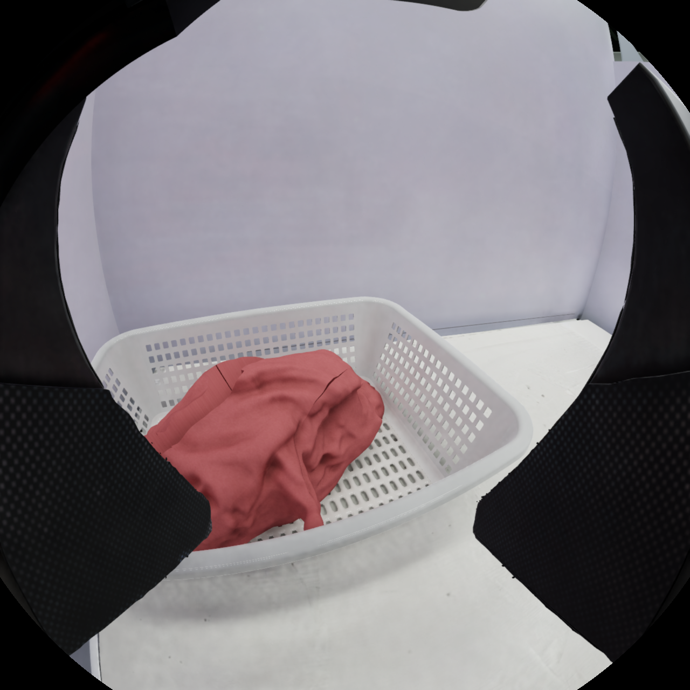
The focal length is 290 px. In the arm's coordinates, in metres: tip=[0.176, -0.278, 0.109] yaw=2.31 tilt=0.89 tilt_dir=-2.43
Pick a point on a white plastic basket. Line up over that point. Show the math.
White plastic basket: at (488, 446)
Where the gripper would land: (334, 592)
Error right in the image ≈ 0.120 m
Error up in the image ≈ 0.091 m
Image right, in the arm's axes = (cos(yaw), sin(yaw)) = (cos(2.31), sin(2.31)) = (-0.674, 0.739)
Image up, in the arm's axes = (-sin(yaw), cos(yaw)) = (-0.739, -0.674)
Move = error right × image right + error up × image up = 0.120 × (-0.674, 0.739) + 0.091 × (-0.739, -0.674) = (-0.148, 0.027) m
Target = tip + move = (0.176, -0.278) + (-0.148, 0.027) = (0.028, -0.251) m
Length of the move = √((-0.148)² + 0.027²) = 0.150 m
Lined up before moving (within 0.02 m)? 0.150 ≥ 0.02, so no
